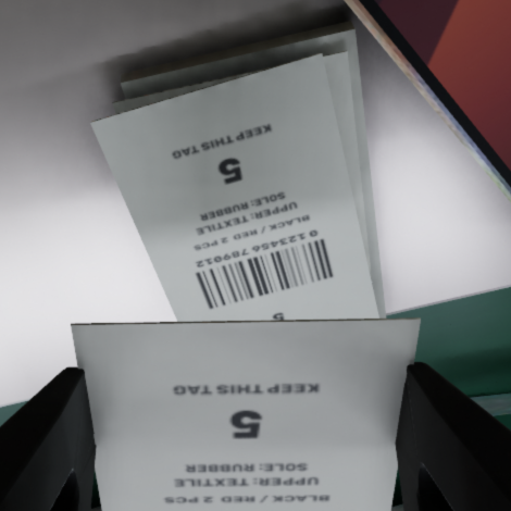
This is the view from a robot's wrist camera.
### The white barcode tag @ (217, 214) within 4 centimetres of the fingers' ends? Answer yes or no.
No

